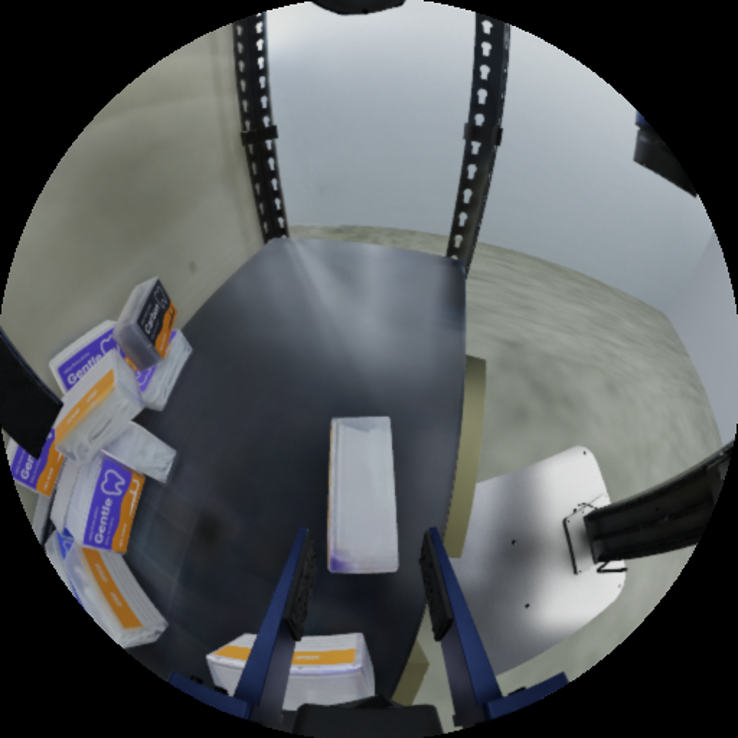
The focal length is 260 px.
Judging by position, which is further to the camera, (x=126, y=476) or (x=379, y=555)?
(x=126, y=476)

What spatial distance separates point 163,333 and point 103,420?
12.1 cm

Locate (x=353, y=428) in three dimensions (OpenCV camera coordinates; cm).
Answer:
(-0.8, 3.3, 13.9)

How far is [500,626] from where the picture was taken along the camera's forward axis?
29.9 centimetres

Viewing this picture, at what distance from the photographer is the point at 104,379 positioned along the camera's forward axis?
0.12m

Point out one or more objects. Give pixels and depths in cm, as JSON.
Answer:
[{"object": "white box", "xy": [362, 476], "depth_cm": 12.3}]

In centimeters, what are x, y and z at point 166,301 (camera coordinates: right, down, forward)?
(-22.7, -7.5, 21.8)

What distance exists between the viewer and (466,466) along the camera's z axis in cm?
26.1

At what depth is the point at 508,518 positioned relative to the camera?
46.0 centimetres

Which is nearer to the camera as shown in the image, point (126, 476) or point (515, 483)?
point (126, 476)

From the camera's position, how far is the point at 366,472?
12.4cm

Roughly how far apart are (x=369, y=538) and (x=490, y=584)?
21.05 inches

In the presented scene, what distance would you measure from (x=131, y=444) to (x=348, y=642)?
199 mm

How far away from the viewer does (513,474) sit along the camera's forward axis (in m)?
0.52

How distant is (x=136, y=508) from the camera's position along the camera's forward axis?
5.52 inches

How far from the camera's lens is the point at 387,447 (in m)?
0.13

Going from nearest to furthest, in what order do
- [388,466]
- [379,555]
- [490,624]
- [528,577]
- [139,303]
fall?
[379,555], [388,466], [139,303], [490,624], [528,577]

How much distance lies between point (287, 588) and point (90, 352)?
253 mm
